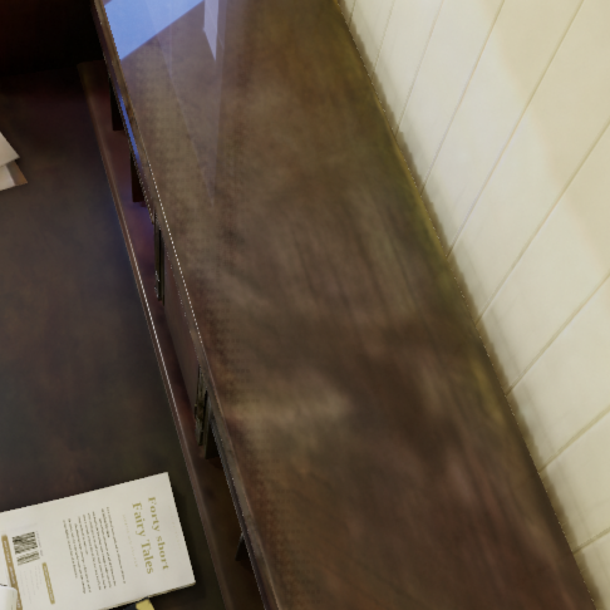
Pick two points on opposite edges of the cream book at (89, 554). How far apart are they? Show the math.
Actual size ≈ 12.7 cm
Endpoints: (74, 495), (103, 609)
Size in pixels = √((103 − 74)² + (609 − 495)²) = 118 px
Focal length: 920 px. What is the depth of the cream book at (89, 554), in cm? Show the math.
Distance = focal length × actual size / size in pixels = 920 × 12.7 / 118 = 99.0 cm
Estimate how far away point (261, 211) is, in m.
0.93
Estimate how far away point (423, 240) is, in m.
0.94
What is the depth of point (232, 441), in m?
0.83
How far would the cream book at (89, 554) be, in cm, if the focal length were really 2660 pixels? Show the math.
Distance = focal length × actual size / size in pixels = 2660 × 12.7 / 118 = 286.3 cm
